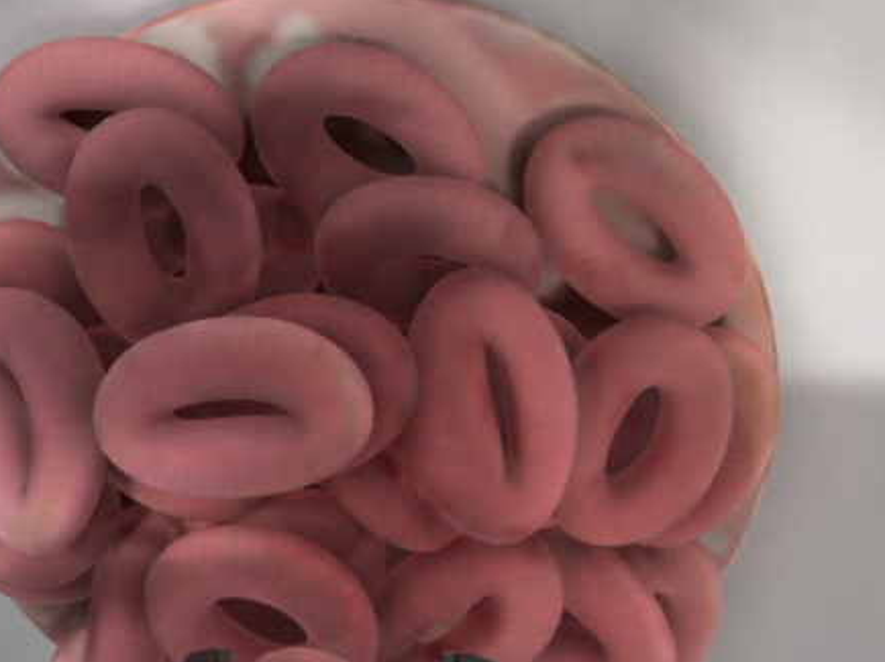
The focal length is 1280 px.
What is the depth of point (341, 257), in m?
0.13
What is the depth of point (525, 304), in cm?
12.8
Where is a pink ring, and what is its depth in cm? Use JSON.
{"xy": [223, 284], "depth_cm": 12.9}
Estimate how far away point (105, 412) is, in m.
0.12
